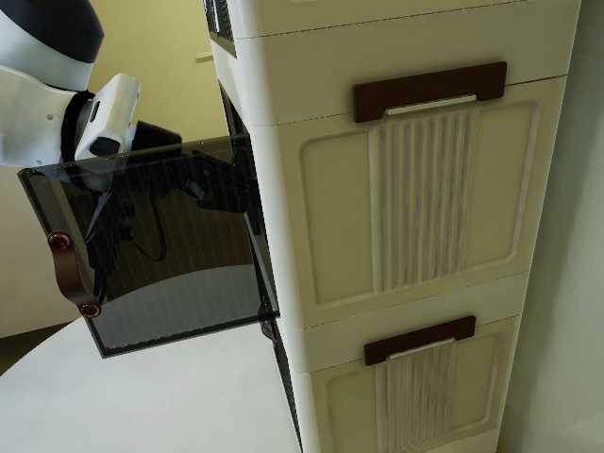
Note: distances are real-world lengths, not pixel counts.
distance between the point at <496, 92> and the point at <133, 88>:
31 centimetres.
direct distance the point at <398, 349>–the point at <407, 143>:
23 centimetres.
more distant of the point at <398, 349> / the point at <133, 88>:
The point at <398, 349>.
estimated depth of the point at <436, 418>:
53 centimetres.
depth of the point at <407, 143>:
35 centimetres.
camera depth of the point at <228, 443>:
67 centimetres.
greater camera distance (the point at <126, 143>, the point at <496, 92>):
The point at <126, 143>.
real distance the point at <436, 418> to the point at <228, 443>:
34 centimetres.
